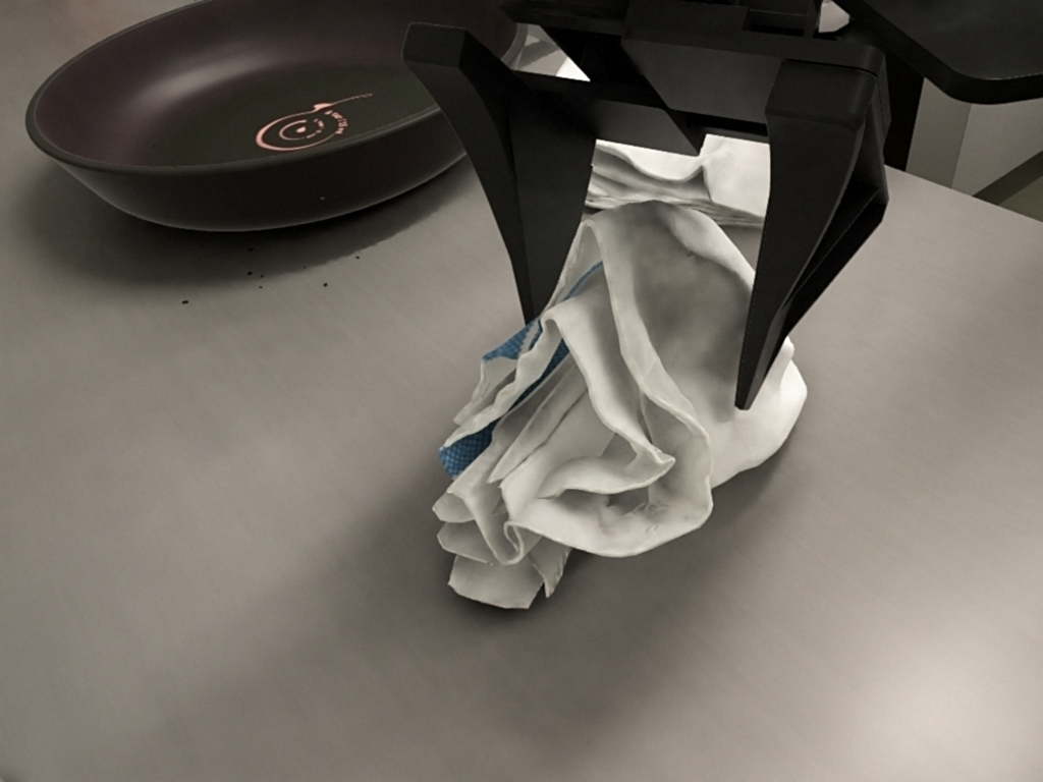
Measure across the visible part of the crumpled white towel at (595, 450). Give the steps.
Actual size ≈ 15.1 cm
Opposite edges: (484, 602), (740, 253)
Apparent size = √((740 − 484)² + (602 − 253)²) = 433 px
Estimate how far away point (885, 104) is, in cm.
21.1
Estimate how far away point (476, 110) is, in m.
0.250
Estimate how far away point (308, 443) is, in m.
0.365
